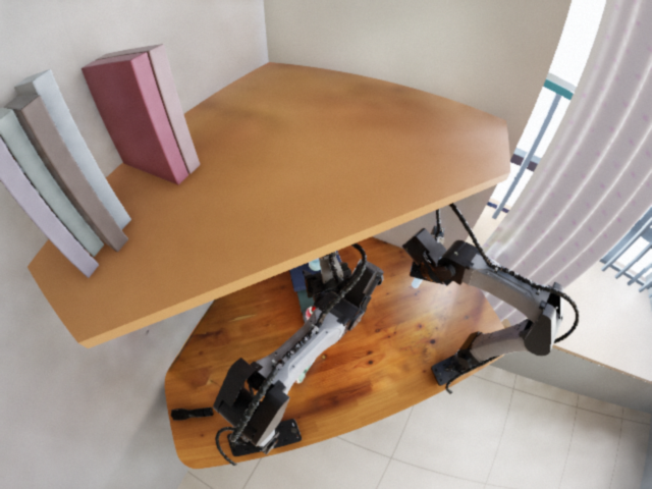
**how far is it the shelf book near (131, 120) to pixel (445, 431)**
1767 millimeters

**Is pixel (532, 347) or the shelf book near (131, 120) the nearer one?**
the shelf book near (131, 120)

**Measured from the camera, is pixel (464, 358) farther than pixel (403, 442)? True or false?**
false

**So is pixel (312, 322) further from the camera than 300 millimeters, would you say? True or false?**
true

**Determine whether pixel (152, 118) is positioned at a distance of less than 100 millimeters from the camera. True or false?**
false

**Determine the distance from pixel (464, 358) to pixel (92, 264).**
818 millimeters

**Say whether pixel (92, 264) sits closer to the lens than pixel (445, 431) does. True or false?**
true

